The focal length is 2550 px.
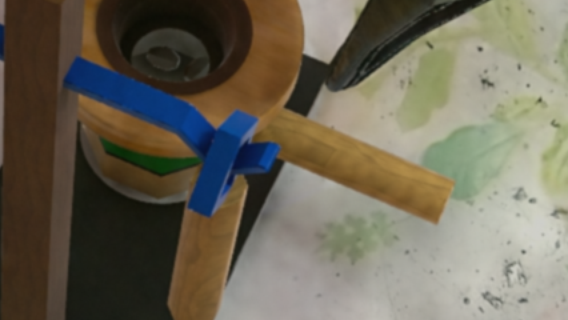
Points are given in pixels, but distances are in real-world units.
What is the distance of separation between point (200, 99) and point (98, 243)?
0.093 m

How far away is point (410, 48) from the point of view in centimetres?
110.2

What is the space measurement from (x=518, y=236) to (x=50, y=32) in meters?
0.360

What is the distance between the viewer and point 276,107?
0.981 m

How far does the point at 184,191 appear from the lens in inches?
41.25

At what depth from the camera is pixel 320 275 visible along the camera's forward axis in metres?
1.046

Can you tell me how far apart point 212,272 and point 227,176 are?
0.070 meters

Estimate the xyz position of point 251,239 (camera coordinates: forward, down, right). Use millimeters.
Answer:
(1051, 33, -13)

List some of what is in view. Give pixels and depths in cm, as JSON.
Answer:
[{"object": "mill", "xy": [403, 191], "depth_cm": 100.7}]

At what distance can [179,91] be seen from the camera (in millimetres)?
975

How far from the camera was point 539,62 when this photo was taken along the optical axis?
1.105 metres

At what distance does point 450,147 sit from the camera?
108.1 centimetres

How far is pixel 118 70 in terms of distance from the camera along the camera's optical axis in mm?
977

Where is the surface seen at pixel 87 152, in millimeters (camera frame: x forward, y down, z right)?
(1053, -3, -81)
